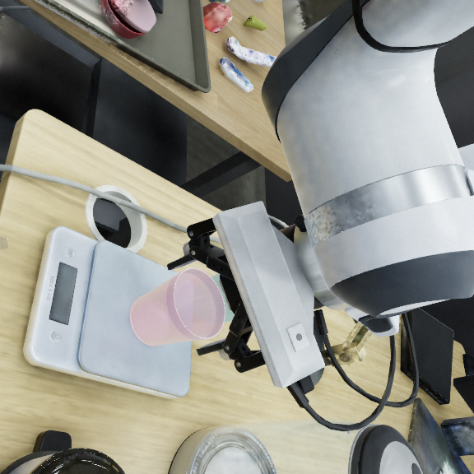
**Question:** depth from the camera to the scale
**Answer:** The image puts the scale at a depth of 0.54 metres.

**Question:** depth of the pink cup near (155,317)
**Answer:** The image puts the pink cup near (155,317) at a depth of 0.54 metres.

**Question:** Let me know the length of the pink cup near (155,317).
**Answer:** Measured end to end, the pink cup near (155,317) is approximately 0.10 metres.

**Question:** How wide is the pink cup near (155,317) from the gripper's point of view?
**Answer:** The true width of the pink cup near (155,317) is 0.07 metres.

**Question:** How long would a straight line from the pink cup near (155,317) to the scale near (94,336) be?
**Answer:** The pink cup near (155,317) and the scale near (94,336) are 0.07 metres apart.

